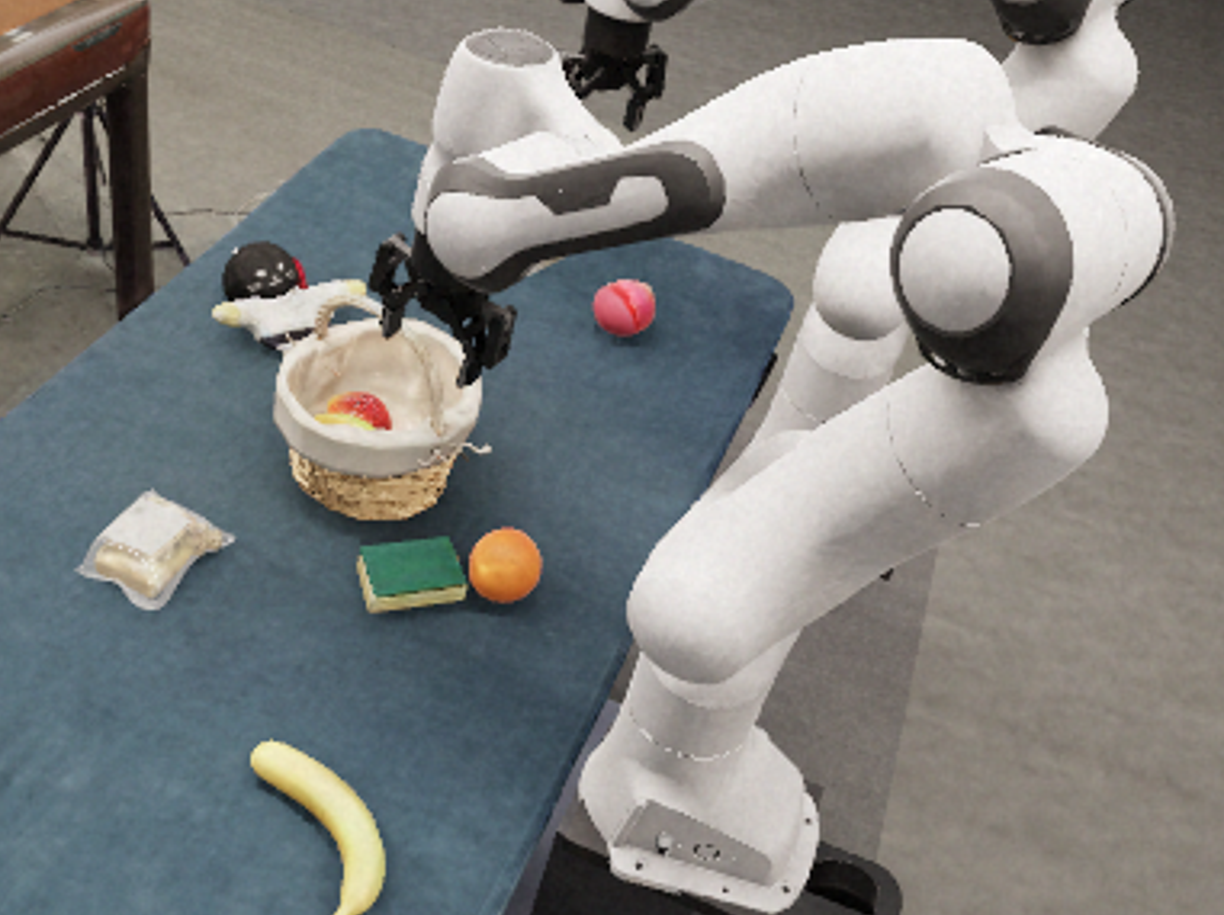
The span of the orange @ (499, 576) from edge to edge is 0.07 metres.
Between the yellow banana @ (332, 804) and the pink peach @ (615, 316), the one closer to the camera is the yellow banana.
